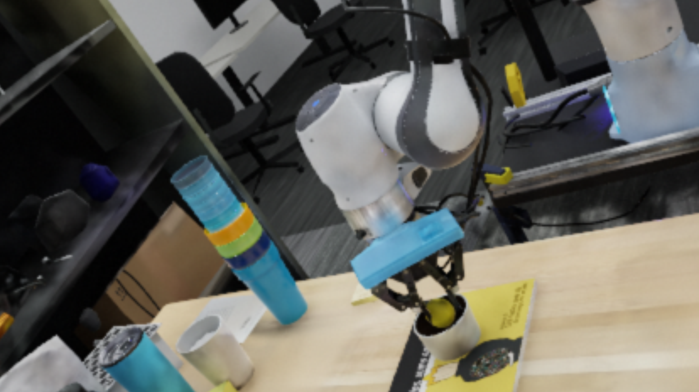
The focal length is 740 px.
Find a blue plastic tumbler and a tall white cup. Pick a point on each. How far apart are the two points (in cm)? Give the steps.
Blue plastic tumbler: at (287, 310), depth ≈ 134.4 cm
Tall white cup: at (225, 352), depth ≈ 124.2 cm
Offset in the image plane ≈ 11.8 cm
Depth offset = 134.4 − 124.2 = 10.2 cm
Straight-line distance = √(offset in the image plane² + depth offset²) = √(11.8² + 10.2²) = 15.6 cm
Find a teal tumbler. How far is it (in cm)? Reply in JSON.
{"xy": [120, 359], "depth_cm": 119.5}
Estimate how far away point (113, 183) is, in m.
2.088
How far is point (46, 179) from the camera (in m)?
2.337
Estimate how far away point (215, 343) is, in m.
1.227
